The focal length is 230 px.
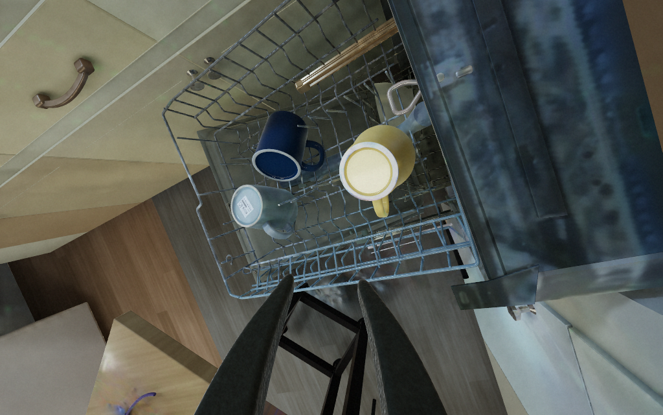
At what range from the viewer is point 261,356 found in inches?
3.66

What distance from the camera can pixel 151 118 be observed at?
57.2 centimetres

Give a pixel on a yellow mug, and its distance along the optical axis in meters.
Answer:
(394, 154), 0.288 meters

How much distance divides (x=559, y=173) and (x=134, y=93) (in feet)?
2.222

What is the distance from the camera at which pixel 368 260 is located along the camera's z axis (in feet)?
3.519

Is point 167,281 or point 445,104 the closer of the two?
point 445,104

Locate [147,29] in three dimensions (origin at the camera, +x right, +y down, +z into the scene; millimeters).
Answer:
(-288, -278, 361)

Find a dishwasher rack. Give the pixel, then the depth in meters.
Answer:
(421,119), 0.334 meters

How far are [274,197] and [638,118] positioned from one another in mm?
396

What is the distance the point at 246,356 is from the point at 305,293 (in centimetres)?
104.8

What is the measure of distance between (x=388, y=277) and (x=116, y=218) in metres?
1.763

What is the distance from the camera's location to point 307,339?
3.960 feet

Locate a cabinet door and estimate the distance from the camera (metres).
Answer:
(17, 198), 0.680 metres

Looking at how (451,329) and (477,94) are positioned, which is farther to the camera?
(451,329)

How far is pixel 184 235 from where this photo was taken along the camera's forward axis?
4.255ft

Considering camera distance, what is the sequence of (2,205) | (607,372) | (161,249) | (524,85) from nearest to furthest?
1. (524,85)
2. (607,372)
3. (2,205)
4. (161,249)

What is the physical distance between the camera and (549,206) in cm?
15.7

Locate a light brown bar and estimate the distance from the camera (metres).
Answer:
[329, 68], 0.398 metres

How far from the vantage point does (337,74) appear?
0.737 metres

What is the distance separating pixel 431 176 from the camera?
2.444 ft

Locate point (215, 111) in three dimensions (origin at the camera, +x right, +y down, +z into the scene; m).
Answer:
(-0.329, -0.274, 0.658)
